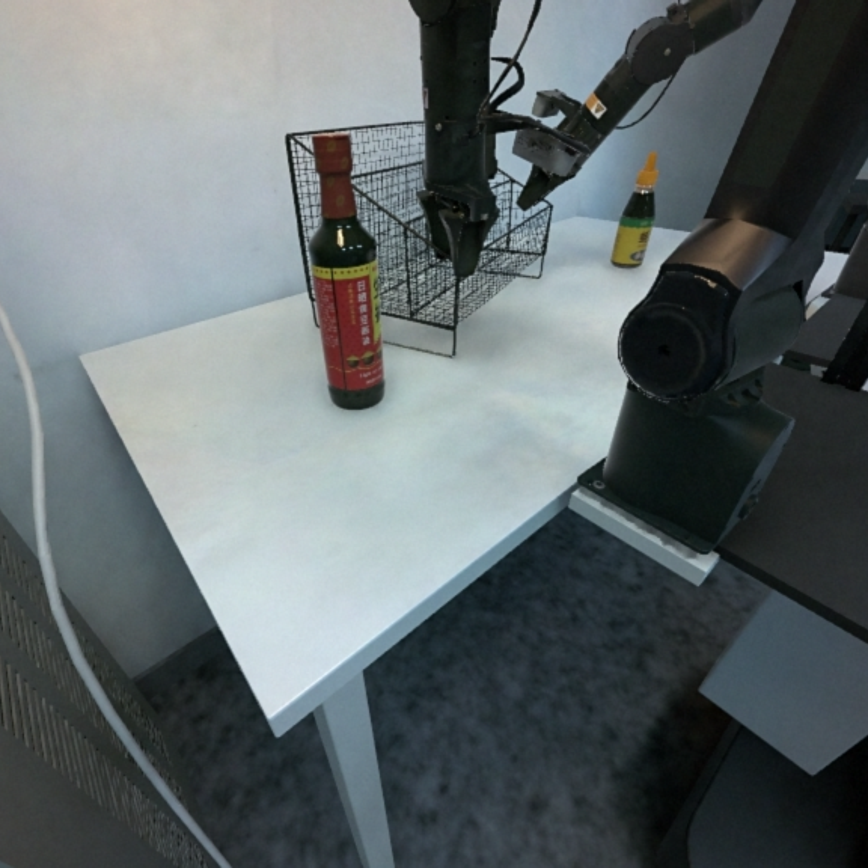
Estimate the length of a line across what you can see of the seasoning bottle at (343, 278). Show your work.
Real size ≈ 24.1 cm
Endpoints: (334, 132), (352, 409)
Apparent size = sqrt((352 - 334)^2 + (409 - 132)^2) = 278 px
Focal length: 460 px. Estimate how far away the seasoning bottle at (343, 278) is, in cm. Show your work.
Distance = focal length * real size / apparent size = 460 * 24.1 / 278 = 39.9 cm
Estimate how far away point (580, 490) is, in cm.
35.1
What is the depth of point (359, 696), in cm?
39.0
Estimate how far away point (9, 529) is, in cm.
55.1
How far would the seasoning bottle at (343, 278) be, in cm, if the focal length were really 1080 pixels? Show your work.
Distance = focal length * real size / apparent size = 1080 * 24.1 / 278 = 93.6 cm
